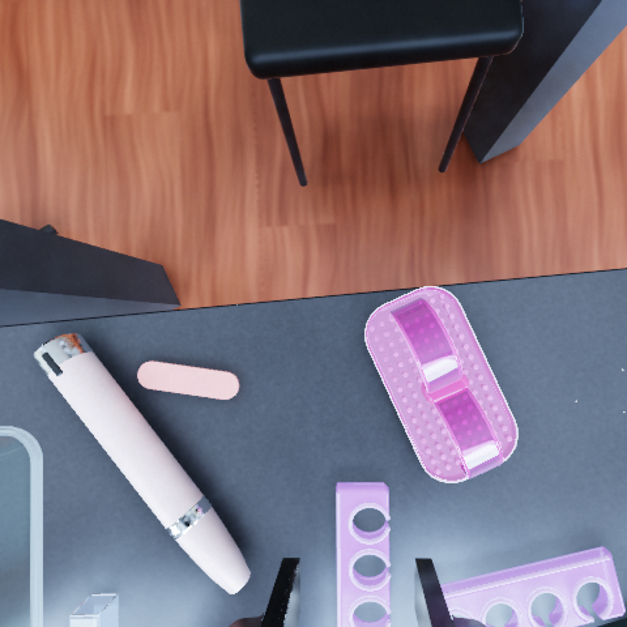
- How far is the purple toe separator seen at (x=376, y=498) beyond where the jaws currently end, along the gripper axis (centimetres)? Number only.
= 2.0
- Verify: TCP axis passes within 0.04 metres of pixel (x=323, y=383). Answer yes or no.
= no
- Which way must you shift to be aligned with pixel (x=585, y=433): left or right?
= right
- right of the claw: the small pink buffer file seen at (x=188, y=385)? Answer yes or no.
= no
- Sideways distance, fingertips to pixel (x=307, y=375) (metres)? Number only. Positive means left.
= 0.024
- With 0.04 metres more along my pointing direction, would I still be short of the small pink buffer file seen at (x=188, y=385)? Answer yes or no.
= no
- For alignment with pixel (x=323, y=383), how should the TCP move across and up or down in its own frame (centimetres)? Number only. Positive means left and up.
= [1.7, 7.3]
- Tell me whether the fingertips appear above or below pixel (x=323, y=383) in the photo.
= below
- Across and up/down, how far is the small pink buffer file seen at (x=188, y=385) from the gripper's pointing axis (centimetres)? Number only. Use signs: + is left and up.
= [8.1, 7.2]
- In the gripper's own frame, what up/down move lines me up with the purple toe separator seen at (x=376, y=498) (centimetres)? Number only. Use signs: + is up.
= 2.2
